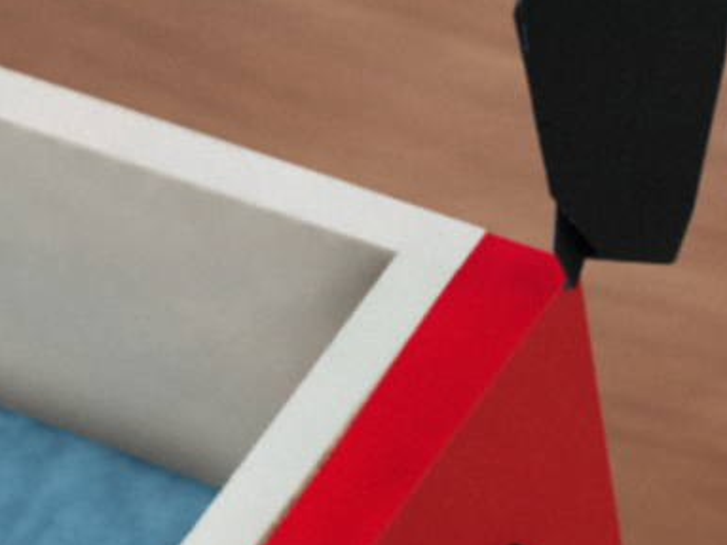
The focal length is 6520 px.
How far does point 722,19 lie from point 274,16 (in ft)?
0.840

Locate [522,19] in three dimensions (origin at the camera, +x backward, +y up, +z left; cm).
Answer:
(-45.8, 1.8, -1.1)

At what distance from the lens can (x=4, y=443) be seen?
0.599 meters

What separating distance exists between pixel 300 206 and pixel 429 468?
3.3 centimetres

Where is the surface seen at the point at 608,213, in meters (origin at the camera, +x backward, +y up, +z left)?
(-0.476, 0.004, -0.018)

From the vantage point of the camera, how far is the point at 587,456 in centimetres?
56.9

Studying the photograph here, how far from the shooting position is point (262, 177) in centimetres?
56.7

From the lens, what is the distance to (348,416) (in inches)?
21.51

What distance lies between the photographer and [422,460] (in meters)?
0.542

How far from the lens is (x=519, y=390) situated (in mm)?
553

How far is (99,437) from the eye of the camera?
1.977 feet

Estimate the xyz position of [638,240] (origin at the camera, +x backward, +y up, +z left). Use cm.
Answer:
(-47.8, 0.2, -2.0)

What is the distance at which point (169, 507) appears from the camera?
59.1cm

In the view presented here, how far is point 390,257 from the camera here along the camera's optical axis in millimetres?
559
